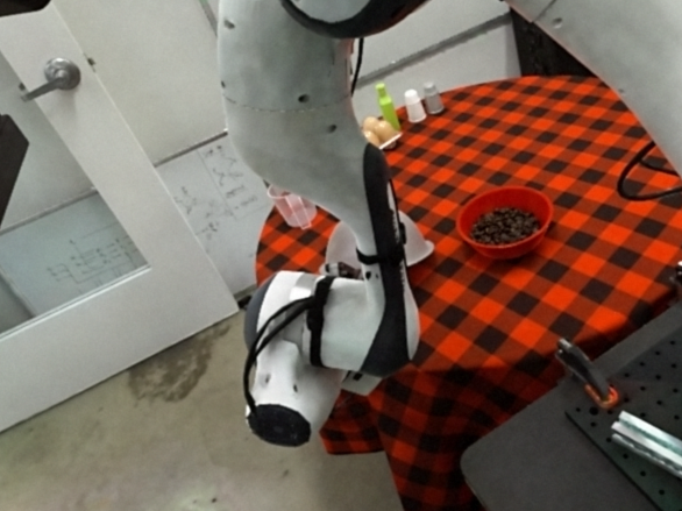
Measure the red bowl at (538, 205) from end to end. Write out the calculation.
Real size ~ 15.8 cm
Edges: (456, 222), (550, 222)
Apparent size = 550 - 456 = 94 px
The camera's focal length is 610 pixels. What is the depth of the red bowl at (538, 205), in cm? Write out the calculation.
Distance from the camera = focal length * real size / apparent size = 610 * 15.8 / 94 = 102.5 cm
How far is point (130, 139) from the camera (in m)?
1.83
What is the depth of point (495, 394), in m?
0.88
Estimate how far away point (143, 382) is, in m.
2.10
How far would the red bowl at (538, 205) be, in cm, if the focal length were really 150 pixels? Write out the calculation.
Distance from the camera = focal length * real size / apparent size = 150 * 15.8 / 94 = 25.2 cm
